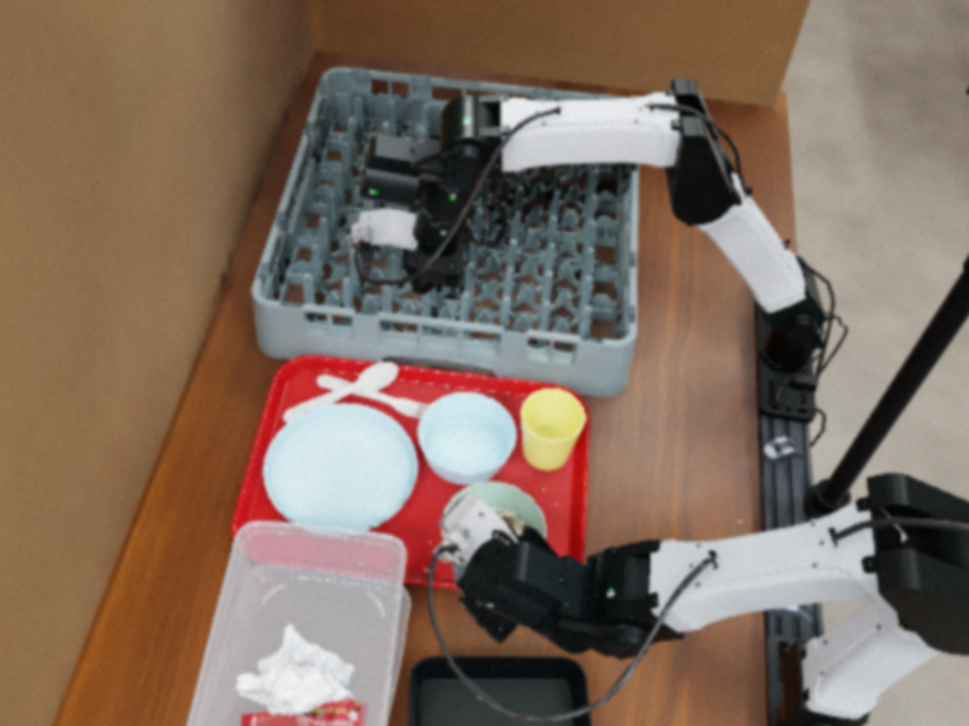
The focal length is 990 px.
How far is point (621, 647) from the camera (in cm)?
80.9
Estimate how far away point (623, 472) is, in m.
1.233
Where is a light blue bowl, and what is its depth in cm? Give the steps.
Position in the image: (472, 430)
Edges: (418, 438), (516, 438)
Size in the image = 516 - 418 = 98 px
True size ≈ 11.9 cm
Distance = focal length × true size / size in the image = 990 × 11.9 / 98 = 120.2 cm
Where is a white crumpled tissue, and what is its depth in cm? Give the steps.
Position in the image: (278, 687)
Edges: (279, 712), (321, 648)
Size in the image = √((321 - 279)² + (712 - 648)²) = 77 px
True size ≈ 8.1 cm
Distance = focal length × true size / size in the image = 990 × 8.1 / 77 = 104.1 cm
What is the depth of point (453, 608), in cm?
112.0
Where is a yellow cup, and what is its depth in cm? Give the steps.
Position in the image: (543, 444)
Edges: (552, 388), (552, 469)
Size in the image = 469 - 388 = 81 px
True size ≈ 9.9 cm
Distance = focal length × true size / size in the image = 990 × 9.9 / 81 = 121.0 cm
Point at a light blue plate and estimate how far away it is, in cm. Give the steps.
Position in the image: (353, 483)
Edges: (266, 456), (416, 474)
Size in the image = √((416 - 266)² + (474 - 456)²) = 151 px
True size ≈ 18.5 cm
Distance = focal length × true size / size in the image = 990 × 18.5 / 151 = 121.3 cm
